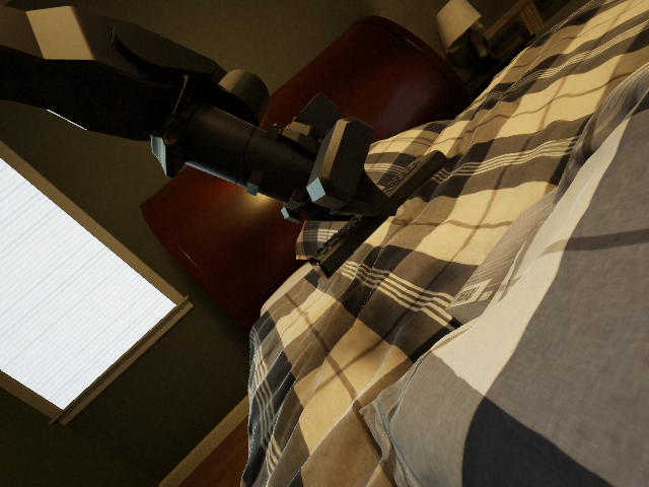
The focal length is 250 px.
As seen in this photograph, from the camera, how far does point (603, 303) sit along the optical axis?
8.4 centimetres

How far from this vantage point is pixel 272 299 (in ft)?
3.210

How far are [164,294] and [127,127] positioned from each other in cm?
154.6

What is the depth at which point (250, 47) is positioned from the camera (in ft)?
4.844

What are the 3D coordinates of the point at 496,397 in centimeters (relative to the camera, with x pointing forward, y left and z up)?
(9.9, -6.8, -6.1)

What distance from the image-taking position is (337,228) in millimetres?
795

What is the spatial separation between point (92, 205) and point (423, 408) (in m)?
1.827

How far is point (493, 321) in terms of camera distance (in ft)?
0.429

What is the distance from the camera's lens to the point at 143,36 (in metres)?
0.178

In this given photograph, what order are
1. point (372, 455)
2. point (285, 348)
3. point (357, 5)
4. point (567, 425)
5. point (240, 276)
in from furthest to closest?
point (357, 5), point (240, 276), point (285, 348), point (372, 455), point (567, 425)

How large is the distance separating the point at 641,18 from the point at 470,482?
0.777 meters

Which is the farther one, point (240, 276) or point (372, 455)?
point (240, 276)

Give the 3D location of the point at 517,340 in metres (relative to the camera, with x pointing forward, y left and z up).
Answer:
(0.106, -0.082, -0.041)

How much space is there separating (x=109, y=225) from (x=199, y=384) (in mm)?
1084

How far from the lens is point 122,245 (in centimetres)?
140.2

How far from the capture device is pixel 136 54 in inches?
6.58

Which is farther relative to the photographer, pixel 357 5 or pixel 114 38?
pixel 357 5
